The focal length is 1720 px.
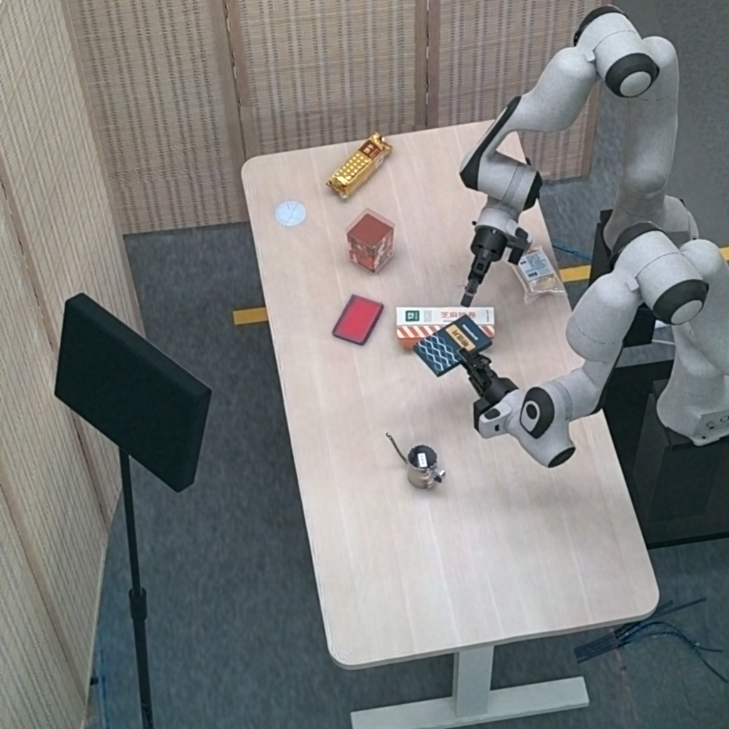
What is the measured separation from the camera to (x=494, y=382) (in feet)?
11.877

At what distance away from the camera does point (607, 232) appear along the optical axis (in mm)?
4087

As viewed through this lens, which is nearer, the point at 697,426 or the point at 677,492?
the point at 697,426

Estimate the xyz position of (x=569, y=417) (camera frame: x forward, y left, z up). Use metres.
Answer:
(3.501, -0.418, -0.108)

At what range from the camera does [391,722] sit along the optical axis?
4.170 m

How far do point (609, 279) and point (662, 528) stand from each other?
1246 millimetres

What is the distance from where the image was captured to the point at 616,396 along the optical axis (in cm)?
454.9

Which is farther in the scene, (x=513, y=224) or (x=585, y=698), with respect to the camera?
(x=585, y=698)

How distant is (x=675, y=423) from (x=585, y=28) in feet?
2.892

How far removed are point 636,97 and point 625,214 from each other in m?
0.390

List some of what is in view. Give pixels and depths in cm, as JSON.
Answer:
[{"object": "dark box", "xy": [440, 353], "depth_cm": 371.2}, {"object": "red patterned container", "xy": [379, 238], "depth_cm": 400.1}, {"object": "silver metal pitcher", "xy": [415, 478], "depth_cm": 372.7}, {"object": "gold biscuit package", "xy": [349, 171], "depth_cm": 419.8}, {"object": "bread", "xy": [530, 270], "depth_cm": 402.0}]

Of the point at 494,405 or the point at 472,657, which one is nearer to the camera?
the point at 494,405

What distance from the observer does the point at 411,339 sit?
154.45 inches

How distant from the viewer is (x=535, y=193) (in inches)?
148.70

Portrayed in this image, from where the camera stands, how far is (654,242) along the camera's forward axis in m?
3.255

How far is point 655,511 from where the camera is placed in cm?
405.4

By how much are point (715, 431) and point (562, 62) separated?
887 millimetres

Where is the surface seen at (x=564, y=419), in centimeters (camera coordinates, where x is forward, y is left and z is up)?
(348.7, -40.4, -11.2)
